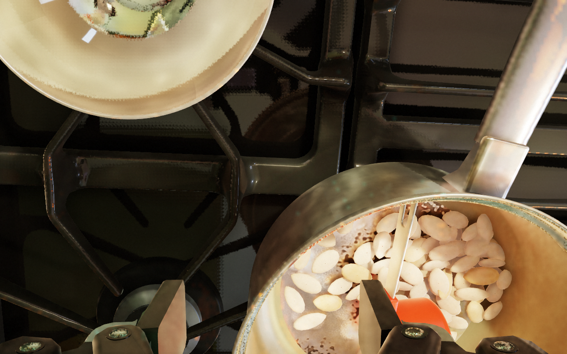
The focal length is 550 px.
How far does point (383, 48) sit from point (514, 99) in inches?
4.34

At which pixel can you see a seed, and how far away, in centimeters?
(302, 279), 31.7 centimeters

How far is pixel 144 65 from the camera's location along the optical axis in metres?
0.266

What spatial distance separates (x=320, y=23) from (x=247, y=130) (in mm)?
80

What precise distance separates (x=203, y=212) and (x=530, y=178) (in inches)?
8.78

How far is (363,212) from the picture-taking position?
8.57 inches

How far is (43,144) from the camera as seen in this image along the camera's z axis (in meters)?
0.345

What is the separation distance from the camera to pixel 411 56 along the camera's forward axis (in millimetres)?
346

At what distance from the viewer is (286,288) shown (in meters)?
0.319

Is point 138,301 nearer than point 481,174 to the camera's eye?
No

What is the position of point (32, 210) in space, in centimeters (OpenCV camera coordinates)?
(-16.2, 2.2, 35.7)

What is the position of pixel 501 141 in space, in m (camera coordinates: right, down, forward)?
(0.088, -0.014, 0.225)

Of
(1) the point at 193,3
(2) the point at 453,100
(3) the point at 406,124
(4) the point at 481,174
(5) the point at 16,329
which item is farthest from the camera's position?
(5) the point at 16,329

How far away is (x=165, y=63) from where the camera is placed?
266 millimetres

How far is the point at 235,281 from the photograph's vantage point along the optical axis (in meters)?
0.385

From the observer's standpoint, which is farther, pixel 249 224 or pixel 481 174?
pixel 249 224

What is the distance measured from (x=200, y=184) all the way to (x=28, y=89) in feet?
0.391

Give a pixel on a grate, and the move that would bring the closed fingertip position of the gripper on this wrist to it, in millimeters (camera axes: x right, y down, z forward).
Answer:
(386, 128), offset (65, -70, 152)

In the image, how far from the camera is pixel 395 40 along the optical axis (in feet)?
1.124
